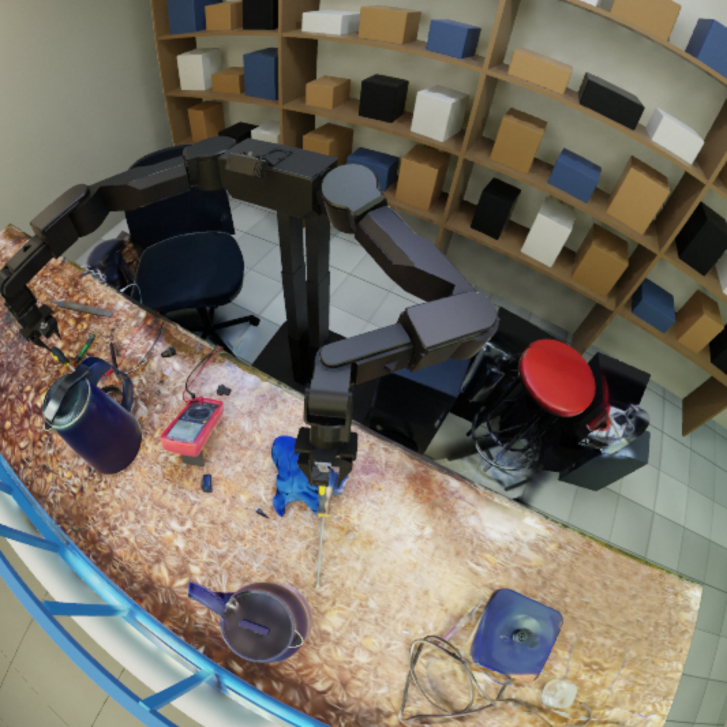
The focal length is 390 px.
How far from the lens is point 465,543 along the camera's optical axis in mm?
738

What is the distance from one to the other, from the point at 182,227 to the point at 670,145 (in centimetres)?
237.8

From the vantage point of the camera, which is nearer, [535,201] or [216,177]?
[216,177]

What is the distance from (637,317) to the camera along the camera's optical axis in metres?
1.78

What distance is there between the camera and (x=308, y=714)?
1.723 ft

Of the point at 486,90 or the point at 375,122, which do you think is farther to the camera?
the point at 375,122

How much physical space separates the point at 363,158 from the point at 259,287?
3.381ft

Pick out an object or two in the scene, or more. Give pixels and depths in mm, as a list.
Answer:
- red digital multimeter (180, 437): 714 mm
- looped power cord (411, 655): 595 mm
- dark blue kettle (82, 424): 611 mm

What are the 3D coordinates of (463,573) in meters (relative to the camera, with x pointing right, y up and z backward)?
(0.201, -0.428, -0.702)

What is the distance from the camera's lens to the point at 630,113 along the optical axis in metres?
1.10

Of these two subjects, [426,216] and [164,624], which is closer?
[164,624]

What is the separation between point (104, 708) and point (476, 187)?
3397 mm

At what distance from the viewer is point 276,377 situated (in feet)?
5.92

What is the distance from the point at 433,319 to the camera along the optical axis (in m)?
0.63

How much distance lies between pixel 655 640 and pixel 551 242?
1.78 m

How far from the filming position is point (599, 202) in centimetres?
156.3

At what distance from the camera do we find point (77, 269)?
1095mm

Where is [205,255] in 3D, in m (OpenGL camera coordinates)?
(-0.759, 0.520, -1.733)
